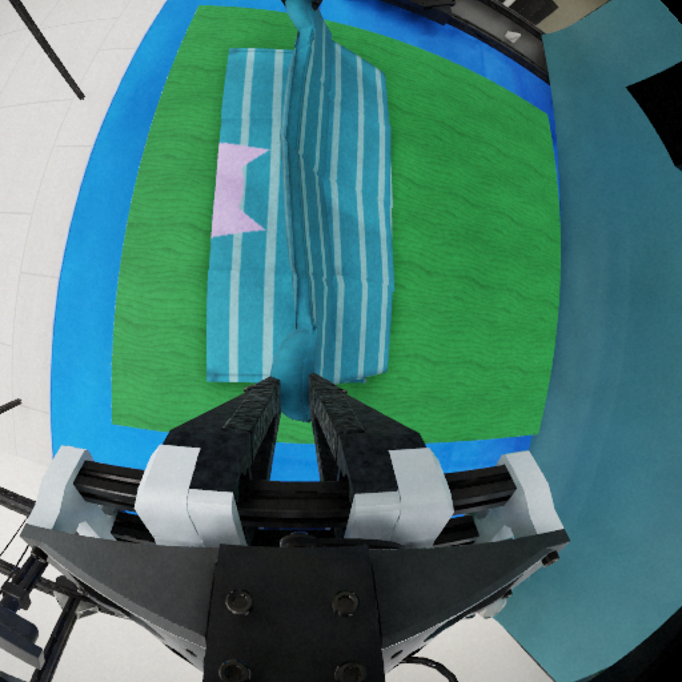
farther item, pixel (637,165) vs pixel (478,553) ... Pixel (637,165)
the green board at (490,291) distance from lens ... 31cm
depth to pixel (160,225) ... 22cm
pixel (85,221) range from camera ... 28cm
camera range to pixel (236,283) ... 23cm
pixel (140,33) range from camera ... 78cm
